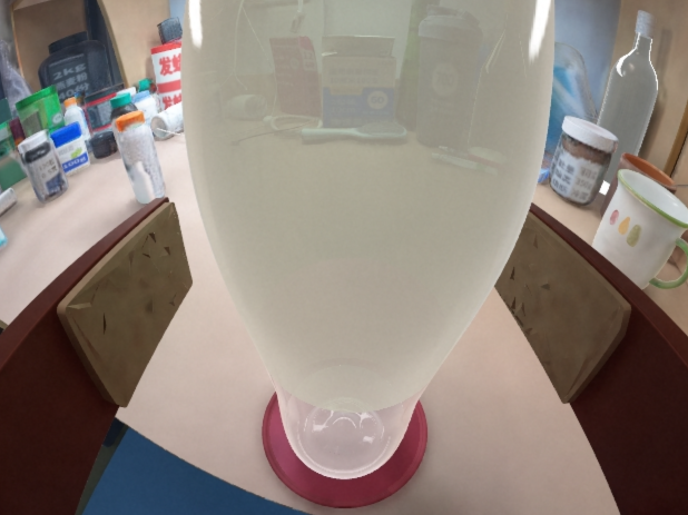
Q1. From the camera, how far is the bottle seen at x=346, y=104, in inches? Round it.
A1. About 1 inch.

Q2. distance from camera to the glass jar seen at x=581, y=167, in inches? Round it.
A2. About 12 inches.

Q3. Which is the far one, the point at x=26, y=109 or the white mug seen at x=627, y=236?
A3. The point at x=26, y=109.

